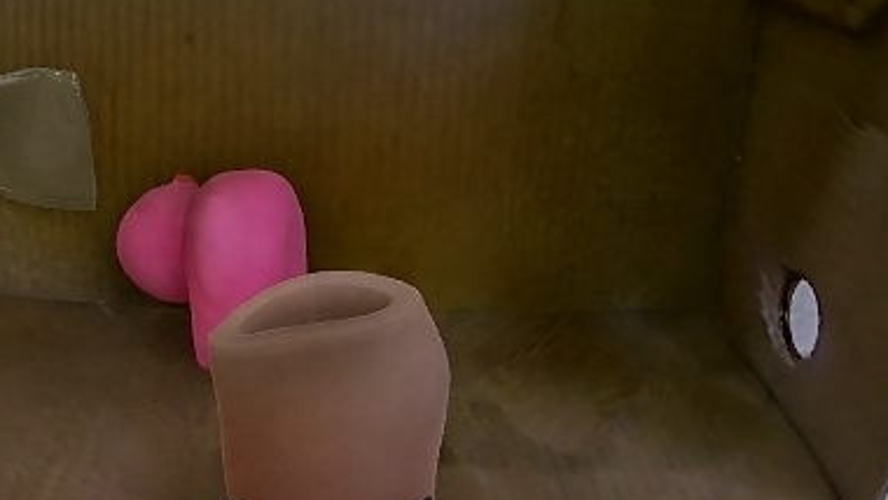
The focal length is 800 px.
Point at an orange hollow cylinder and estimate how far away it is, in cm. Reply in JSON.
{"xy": [340, 480], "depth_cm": 8.7}
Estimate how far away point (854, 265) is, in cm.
15.1
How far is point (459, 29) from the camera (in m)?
0.199
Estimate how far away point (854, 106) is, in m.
0.153
